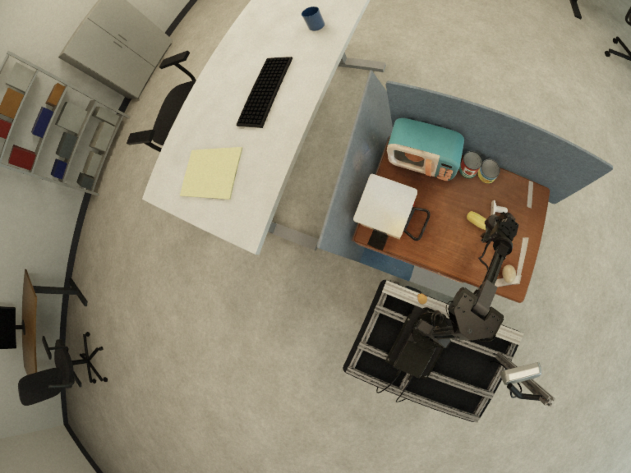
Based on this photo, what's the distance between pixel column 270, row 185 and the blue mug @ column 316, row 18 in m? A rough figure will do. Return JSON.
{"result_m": 0.77}

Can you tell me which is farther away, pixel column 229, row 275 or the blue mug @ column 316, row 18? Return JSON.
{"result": "pixel column 229, row 275"}

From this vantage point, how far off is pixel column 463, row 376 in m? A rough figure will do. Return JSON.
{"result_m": 0.72}

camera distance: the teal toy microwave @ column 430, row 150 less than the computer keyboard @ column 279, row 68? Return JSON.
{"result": true}

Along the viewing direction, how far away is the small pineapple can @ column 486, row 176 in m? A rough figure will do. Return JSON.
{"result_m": 0.72}

